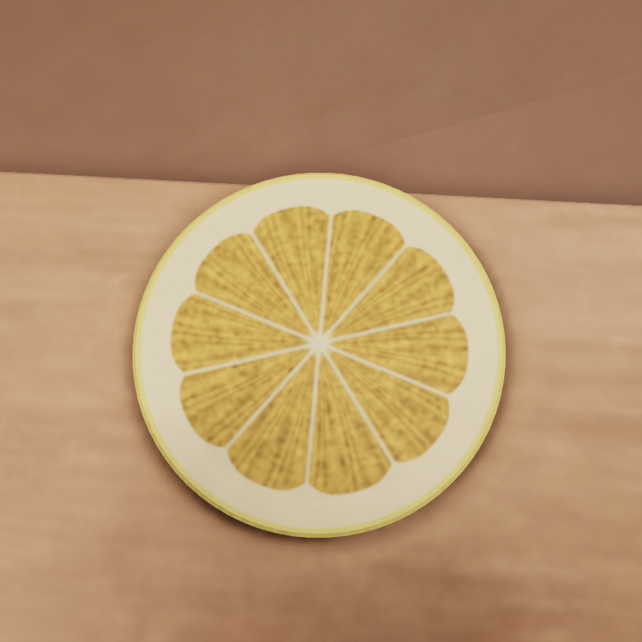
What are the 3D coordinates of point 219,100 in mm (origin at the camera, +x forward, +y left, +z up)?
(149, 21, 45)

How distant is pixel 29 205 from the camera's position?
0.124 m

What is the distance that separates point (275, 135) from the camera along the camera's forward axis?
14.7 cm

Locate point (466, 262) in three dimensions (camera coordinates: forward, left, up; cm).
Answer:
(11.7, -2.3, 0.9)

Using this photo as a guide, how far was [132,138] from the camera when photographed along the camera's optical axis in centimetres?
14.7

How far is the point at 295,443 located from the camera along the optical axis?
0.362 feet

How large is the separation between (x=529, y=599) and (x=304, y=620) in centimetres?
3.3

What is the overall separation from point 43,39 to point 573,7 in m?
0.111

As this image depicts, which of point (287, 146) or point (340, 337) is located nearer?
point (340, 337)

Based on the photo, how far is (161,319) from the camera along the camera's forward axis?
4.52 inches

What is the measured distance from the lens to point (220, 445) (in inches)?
4.34

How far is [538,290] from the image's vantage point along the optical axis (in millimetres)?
120

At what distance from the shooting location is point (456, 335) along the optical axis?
114mm

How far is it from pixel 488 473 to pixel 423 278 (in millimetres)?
32

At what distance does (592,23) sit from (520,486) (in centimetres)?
10.1

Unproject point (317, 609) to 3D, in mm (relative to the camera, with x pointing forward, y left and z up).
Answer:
(108, 0, -42)

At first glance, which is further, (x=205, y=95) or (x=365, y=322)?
(x=205, y=95)

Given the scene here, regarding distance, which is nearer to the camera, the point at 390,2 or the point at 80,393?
the point at 80,393

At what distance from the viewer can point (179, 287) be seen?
0.116 meters
